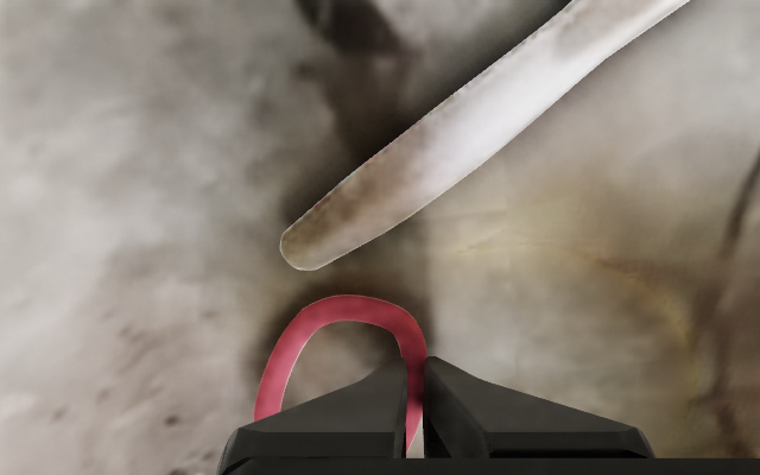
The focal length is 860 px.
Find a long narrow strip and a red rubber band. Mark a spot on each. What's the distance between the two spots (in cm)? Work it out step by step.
Long narrow strip: pixel (502, 83), depth ≈ 13.0 cm
Red rubber band: pixel (398, 323), depth ≈ 16.1 cm
Difference across the image ≈ 4.2 cm
Depth difference = 16.1 - 13.0 = 3.1 cm
Distance = √(difference across the image² + depth difference²) = √(4.2² + 3.1²) = 5.2 cm
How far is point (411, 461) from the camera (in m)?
0.093
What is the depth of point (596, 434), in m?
0.098
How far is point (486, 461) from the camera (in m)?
0.093
